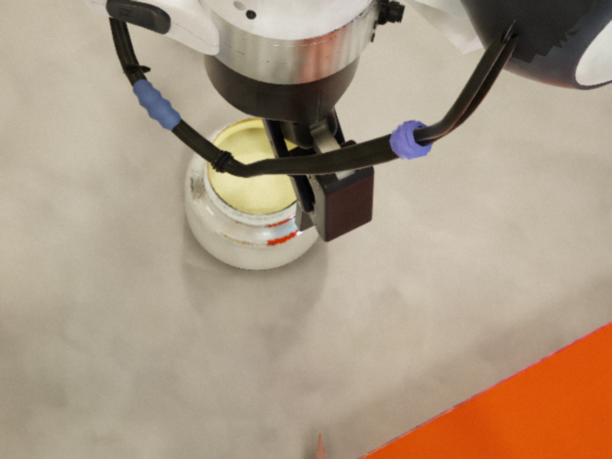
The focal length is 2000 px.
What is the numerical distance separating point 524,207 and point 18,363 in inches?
11.95

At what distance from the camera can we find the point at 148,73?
117.8cm

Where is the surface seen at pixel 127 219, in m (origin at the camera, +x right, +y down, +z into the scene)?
(-0.102, -0.006, 1.145)

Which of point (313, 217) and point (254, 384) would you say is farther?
point (254, 384)

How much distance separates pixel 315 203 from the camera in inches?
39.15

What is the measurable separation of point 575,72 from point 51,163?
1.470 ft

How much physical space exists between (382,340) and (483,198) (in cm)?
10.6

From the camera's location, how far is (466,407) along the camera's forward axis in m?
1.009

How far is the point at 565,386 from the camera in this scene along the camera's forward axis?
1.016 meters

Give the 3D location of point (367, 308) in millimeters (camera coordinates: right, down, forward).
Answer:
(35, 45, 1133)

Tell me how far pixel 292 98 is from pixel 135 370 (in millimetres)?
258

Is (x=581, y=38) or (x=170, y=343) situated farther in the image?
(x=170, y=343)

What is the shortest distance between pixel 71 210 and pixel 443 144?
0.721ft

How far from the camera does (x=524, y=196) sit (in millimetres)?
1163

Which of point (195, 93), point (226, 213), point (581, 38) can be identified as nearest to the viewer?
point (581, 38)

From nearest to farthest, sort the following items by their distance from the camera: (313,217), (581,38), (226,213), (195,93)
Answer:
1. (581,38)
2. (313,217)
3. (226,213)
4. (195,93)

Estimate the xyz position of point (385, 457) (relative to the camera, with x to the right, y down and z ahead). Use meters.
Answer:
(0.040, 0.114, 0.996)

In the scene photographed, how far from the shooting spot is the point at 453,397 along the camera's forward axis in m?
1.117

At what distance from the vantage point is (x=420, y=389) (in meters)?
1.117

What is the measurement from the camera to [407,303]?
3.724 feet

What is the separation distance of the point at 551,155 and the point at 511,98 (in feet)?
0.138

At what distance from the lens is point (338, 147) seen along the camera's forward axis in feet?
3.122

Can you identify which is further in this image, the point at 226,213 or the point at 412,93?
the point at 412,93
